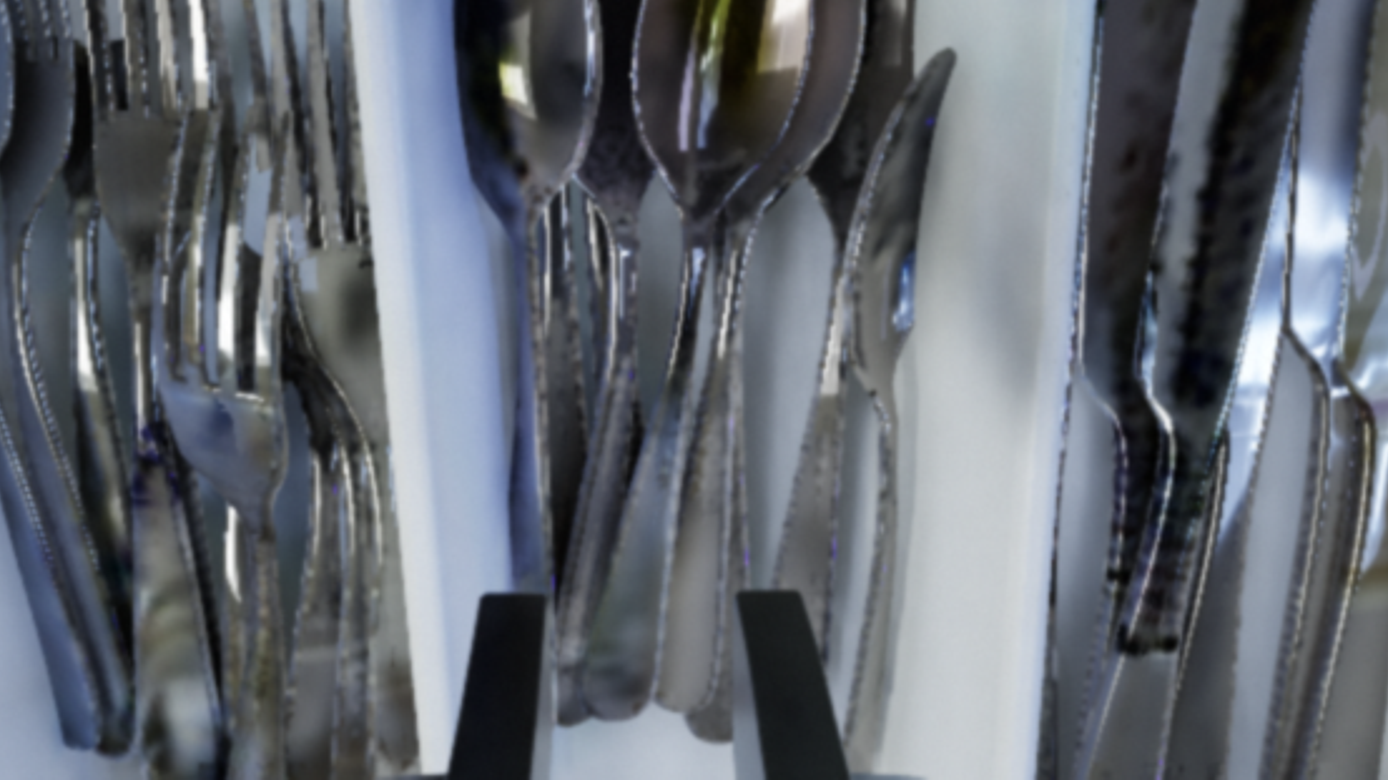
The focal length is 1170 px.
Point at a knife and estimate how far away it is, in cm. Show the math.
Pixel: (1211, 136)
Opposite edges: (1147, 266), (1257, 288)
Apparent size = sqrt((1257 - 1147)^2 + (288 - 266)^2) = 112 px
True size: about 1.9 cm
Depth = focal length * true size / apparent size = 1170 * 1.9 / 112 = 19.8 cm
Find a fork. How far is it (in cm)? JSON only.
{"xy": [325, 565], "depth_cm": 21.6}
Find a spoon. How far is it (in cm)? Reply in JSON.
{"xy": [741, 33], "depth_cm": 18.9}
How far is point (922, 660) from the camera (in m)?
0.22
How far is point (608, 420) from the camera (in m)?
0.20
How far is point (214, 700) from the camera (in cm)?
22.8
